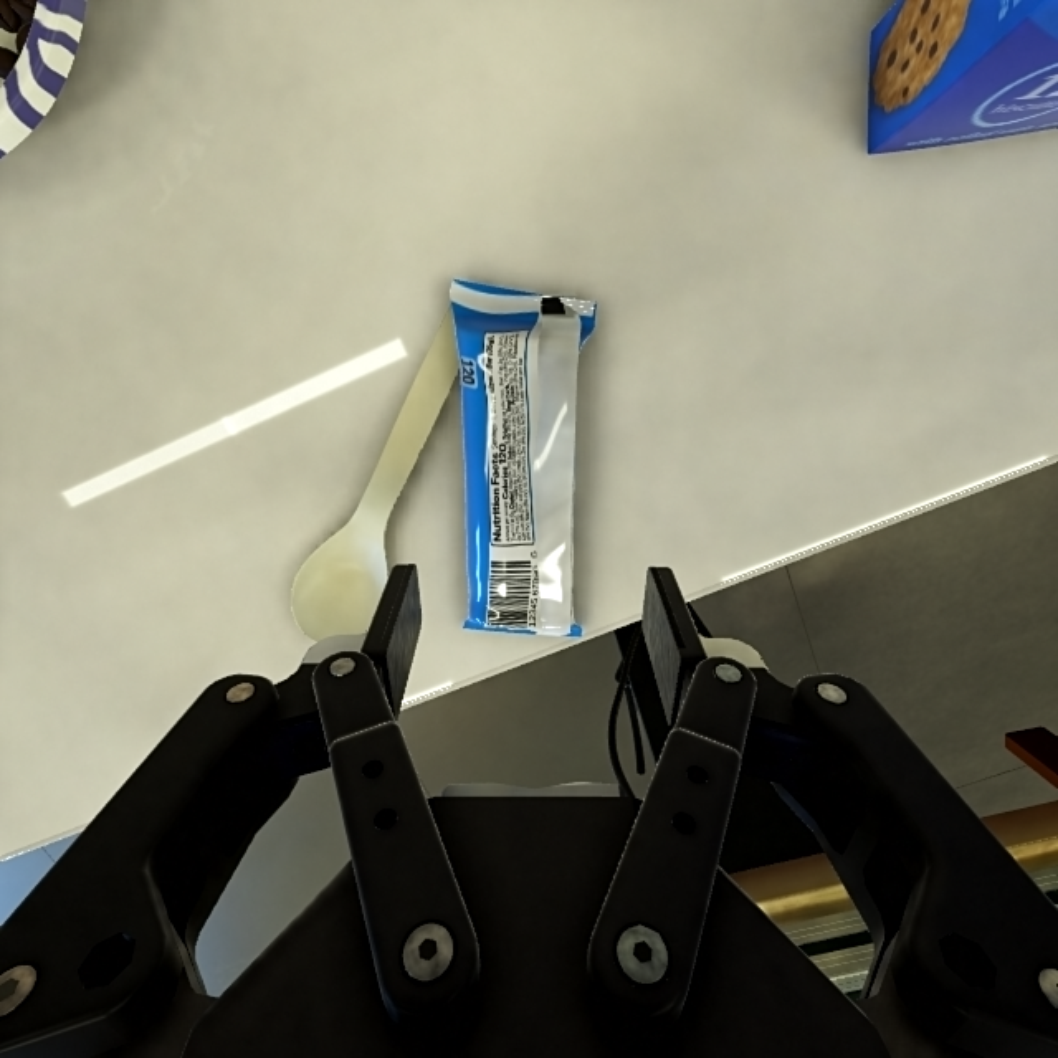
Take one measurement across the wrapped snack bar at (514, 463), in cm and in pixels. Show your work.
True span ≈ 12.6 cm
Endpoints: (507, 632), (523, 291)
Span in the image = sqrt((523 - 507)^2 + (632 - 291)^2) = 341 px
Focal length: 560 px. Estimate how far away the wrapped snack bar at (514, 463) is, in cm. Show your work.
Distance from the camera = focal length * true span / span in the image = 560 * 12.6 / 341 = 20.7 cm
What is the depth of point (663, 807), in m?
0.082
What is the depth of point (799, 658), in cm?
121.1
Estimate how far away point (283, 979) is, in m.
0.069
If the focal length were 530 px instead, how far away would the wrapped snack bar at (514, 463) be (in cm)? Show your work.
Distance from the camera = focal length * true span / span in the image = 530 * 12.6 / 341 = 19.6 cm
